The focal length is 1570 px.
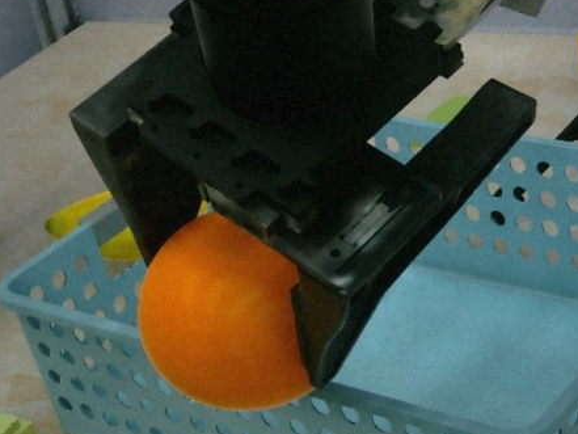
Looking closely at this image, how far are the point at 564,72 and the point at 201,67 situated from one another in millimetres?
548

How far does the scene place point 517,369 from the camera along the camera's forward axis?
28.79 inches

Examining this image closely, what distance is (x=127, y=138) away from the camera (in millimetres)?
549

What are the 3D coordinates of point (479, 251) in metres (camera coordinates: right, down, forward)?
(0.097, 0.017, 0.799)

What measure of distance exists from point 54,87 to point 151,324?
665 millimetres

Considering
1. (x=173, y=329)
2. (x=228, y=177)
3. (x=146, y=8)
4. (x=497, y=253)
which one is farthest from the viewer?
(x=146, y=8)

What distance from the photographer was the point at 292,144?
496 millimetres

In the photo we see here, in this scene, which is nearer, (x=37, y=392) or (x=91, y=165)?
(x=37, y=392)

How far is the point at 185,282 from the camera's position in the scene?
1.806ft

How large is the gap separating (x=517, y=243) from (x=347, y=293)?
307mm

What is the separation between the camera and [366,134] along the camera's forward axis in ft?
1.654

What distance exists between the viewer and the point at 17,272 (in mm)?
730

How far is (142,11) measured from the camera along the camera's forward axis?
52.05 inches

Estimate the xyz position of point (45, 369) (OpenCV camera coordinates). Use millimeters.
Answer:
(-113, 71, 731)

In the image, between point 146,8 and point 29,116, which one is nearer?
point 29,116

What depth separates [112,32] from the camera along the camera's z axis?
4.198ft

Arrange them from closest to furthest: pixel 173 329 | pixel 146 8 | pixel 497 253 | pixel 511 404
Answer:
pixel 173 329, pixel 511 404, pixel 497 253, pixel 146 8

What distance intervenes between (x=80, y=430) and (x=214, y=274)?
0.221 meters

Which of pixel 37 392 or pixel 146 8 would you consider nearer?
pixel 37 392

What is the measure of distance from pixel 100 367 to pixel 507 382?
0.614 feet

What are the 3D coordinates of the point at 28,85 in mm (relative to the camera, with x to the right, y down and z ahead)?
(-201, -101, 1208)

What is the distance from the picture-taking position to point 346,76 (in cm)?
49.4

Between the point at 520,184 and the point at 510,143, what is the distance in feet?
0.777
